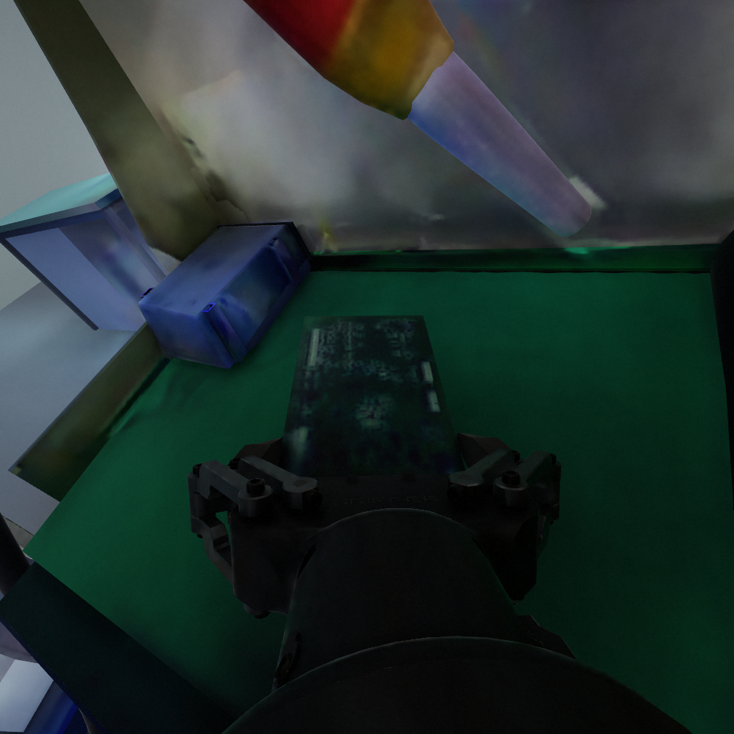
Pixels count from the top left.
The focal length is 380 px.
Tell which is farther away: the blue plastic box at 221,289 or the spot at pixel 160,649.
the blue plastic box at 221,289

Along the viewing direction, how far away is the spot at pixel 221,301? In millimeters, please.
approximately 421 mm

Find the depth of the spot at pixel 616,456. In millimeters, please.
approximately 261 mm

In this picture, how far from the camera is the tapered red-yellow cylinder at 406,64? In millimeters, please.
approximately 213 mm

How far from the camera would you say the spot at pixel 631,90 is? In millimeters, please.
approximately 287 mm

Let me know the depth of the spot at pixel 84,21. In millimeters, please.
approximately 411 mm

